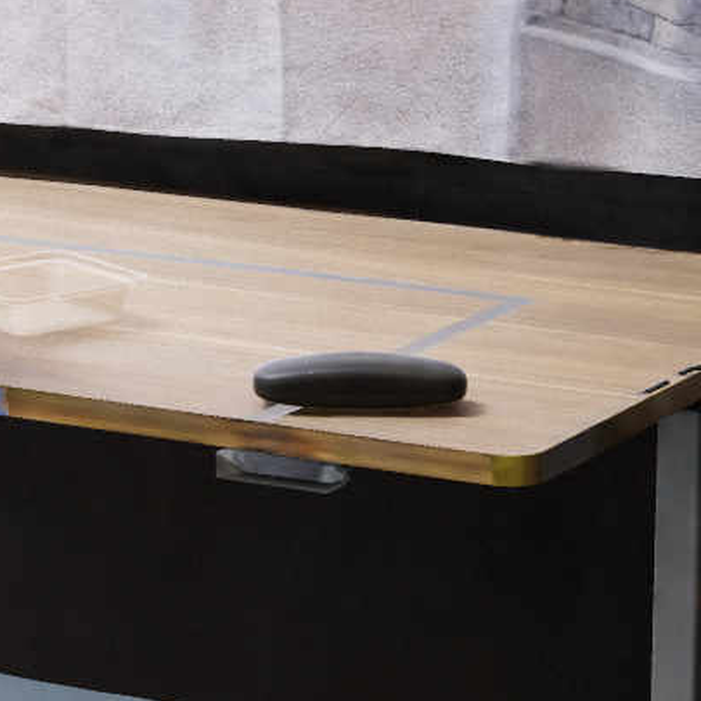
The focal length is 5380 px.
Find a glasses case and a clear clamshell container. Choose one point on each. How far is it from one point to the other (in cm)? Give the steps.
Glasses case: pixel (418, 383), depth ≈ 410.2 cm
Clear clamshell container: pixel (28, 307), depth ≈ 434.4 cm
Gap in the image plane ≈ 30.2 cm
Depth gap = 434.4 − 410.2 = 24.2 cm
Total distance = √(gap in the image plane² + depth gap²) = √(30.2² + 24.2²) = 38.7 cm
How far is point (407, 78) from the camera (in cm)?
474.8
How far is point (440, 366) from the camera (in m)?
4.123
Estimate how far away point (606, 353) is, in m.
4.309
